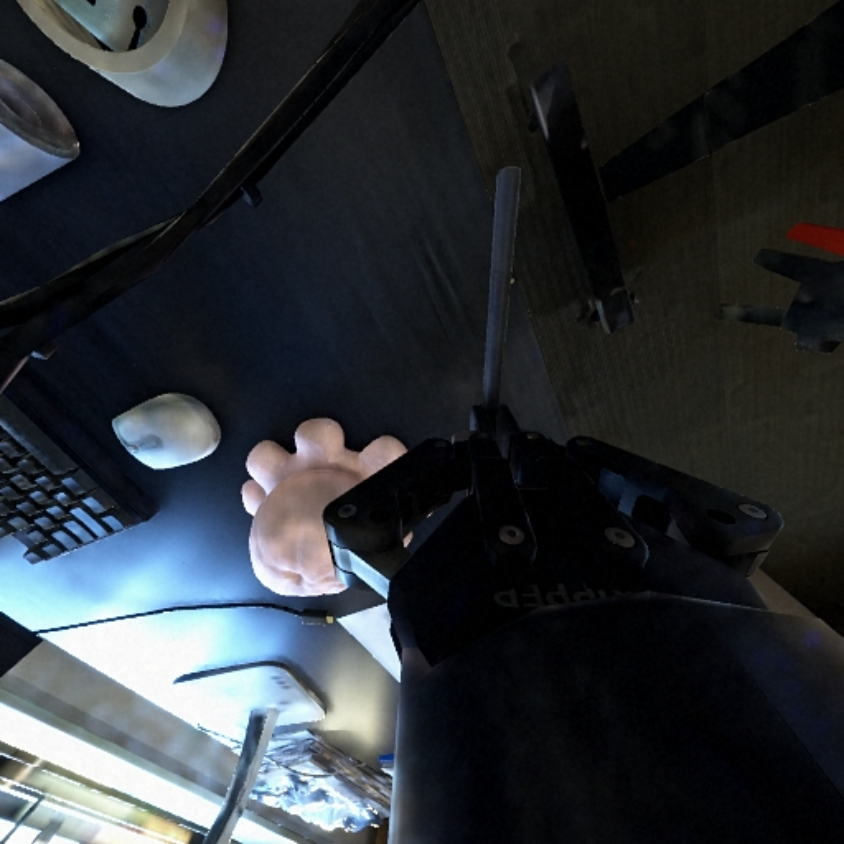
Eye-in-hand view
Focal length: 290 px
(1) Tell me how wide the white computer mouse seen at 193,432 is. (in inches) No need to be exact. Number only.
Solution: 3
